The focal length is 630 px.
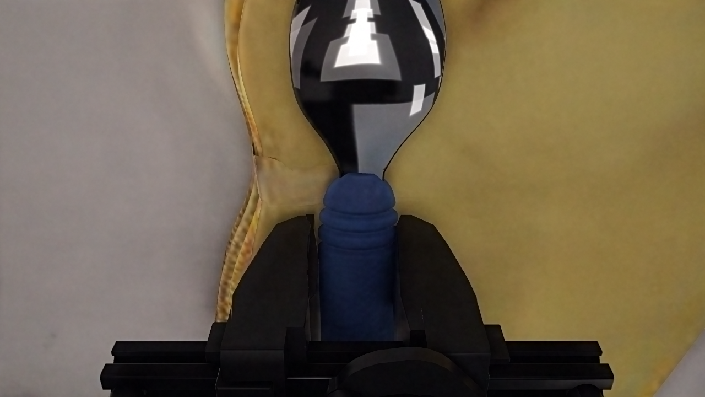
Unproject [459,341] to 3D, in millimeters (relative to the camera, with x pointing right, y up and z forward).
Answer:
(20, -27, 118)

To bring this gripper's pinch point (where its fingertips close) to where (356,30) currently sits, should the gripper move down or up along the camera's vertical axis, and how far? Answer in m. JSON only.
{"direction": "up", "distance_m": 0.048}

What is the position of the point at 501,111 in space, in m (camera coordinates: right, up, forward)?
(0.036, 0.021, 0.152)

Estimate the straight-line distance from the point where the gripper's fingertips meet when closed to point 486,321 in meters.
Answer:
0.056

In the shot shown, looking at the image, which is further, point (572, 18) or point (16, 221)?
point (16, 221)

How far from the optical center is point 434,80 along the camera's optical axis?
0.130 metres

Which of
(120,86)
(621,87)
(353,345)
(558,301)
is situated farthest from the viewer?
(558,301)

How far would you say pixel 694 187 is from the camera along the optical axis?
172mm

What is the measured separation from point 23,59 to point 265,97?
0.228 ft

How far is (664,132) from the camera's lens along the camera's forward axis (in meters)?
0.159

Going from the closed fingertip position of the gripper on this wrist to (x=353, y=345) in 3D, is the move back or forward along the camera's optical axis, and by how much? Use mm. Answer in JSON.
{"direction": "back", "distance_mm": 36}

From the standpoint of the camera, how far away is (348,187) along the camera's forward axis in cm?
14.4

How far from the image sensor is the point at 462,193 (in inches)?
6.78

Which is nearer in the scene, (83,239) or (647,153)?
(647,153)

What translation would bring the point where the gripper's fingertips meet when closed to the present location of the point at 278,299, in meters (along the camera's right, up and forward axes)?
(-0.016, -0.006, -0.038)

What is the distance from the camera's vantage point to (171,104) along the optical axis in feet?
0.567

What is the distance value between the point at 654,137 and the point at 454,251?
0.061m

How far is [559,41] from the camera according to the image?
14.3 centimetres

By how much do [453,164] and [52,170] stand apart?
0.116 m

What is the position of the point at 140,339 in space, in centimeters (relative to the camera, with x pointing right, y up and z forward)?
(-7.3, -4.8, 21.6)

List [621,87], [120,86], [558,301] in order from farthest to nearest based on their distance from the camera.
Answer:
[558,301], [120,86], [621,87]

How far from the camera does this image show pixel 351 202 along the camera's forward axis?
14.5 cm

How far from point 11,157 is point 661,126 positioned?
17.8 centimetres

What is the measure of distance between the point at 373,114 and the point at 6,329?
160 millimetres

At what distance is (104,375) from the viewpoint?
122mm

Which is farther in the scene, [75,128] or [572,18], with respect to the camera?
[75,128]

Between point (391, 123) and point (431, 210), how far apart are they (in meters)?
0.046
